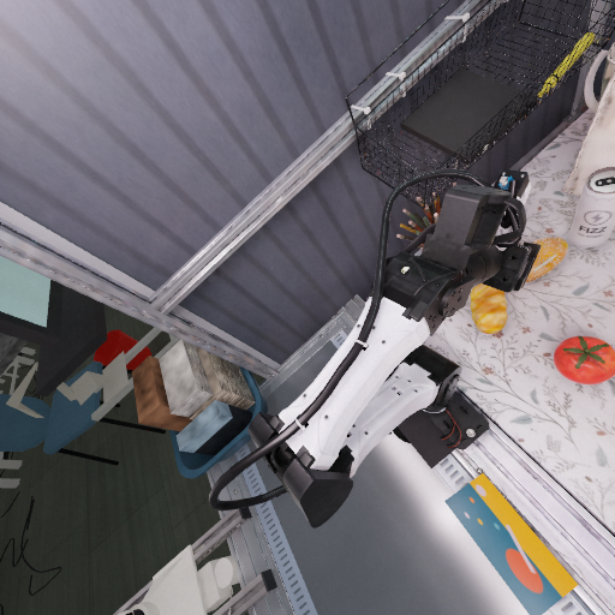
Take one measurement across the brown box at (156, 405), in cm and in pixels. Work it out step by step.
Physical span ≈ 17.4 cm
Endpoints: (135, 368), (170, 429)
Span in pixels = √((170 − 135)² + (429 − 368)²) = 70 px
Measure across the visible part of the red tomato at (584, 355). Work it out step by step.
Physical span ≈ 7.2 cm
Endpoints: (584, 336), (584, 384)
Span in pixels = 384 − 336 = 48 px
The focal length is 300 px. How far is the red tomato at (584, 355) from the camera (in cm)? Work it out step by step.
Distance from the camera = focal length × physical span ÷ span in pixels = 300 × 7.2 ÷ 48 = 45.0 cm
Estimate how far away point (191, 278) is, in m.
0.492
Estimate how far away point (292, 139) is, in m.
0.467
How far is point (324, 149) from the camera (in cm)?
47.1
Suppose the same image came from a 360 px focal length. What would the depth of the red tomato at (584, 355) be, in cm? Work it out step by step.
Distance from the camera = focal length × physical span ÷ span in pixels = 360 × 7.2 ÷ 48 = 54.0 cm
